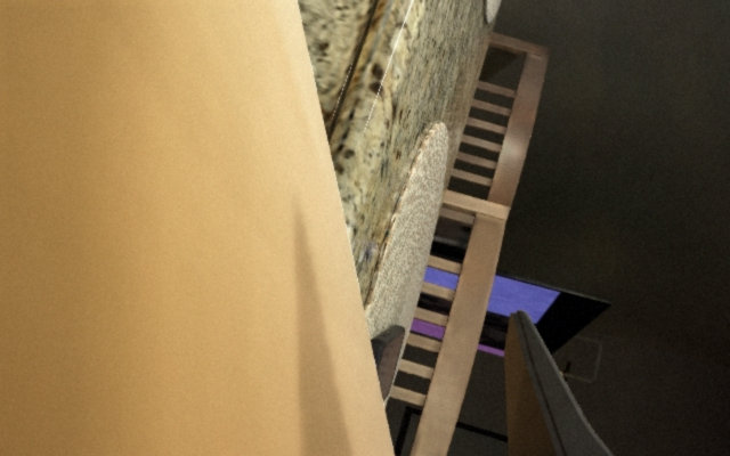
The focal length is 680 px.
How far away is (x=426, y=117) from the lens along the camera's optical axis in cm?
58.5

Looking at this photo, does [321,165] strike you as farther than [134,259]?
Yes

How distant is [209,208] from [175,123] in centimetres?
1.2

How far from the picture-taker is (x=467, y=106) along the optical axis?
914mm

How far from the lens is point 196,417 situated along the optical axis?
0.066 m

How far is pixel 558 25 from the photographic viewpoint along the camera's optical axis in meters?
1.570

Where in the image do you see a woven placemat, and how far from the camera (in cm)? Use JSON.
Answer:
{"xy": [384, 296], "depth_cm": 58.8}

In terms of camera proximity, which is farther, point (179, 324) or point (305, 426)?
point (305, 426)

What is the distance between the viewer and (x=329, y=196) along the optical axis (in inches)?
11.09

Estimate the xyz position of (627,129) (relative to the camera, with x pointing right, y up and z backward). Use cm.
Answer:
(73.6, 27.6, -190.1)

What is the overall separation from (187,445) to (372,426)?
18.3 cm

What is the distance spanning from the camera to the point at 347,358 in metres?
0.210

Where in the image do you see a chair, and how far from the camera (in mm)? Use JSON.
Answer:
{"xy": [451, 349], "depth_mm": 1112}

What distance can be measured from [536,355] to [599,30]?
5.191ft

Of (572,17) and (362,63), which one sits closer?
(362,63)

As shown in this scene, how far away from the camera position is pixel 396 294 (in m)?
0.660

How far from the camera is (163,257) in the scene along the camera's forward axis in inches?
2.65

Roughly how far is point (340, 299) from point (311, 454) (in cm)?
11.5

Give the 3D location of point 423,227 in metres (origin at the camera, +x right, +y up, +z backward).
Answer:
(0.064, 0.001, -0.741)
